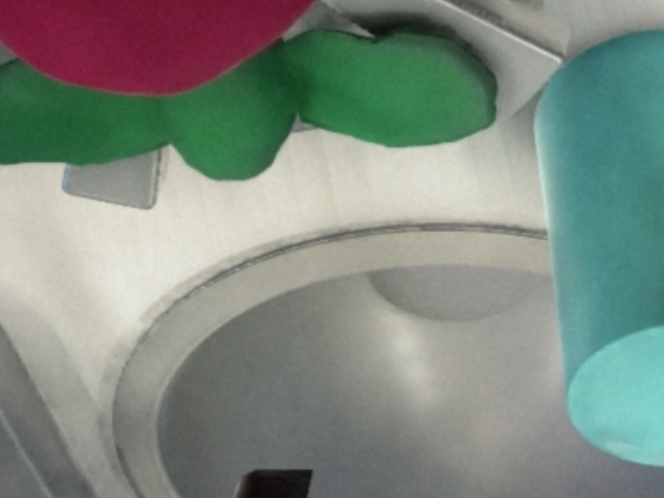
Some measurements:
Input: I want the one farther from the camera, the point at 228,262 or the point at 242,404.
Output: The point at 242,404.
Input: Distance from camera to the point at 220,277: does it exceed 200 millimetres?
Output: Yes.
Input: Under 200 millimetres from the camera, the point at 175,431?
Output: No.
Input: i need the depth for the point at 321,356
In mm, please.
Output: 440 millimetres.
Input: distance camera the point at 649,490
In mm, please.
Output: 420 millimetres.
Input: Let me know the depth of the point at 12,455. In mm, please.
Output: 368 millimetres.
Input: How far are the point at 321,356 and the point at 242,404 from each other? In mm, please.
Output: 28 millimetres.
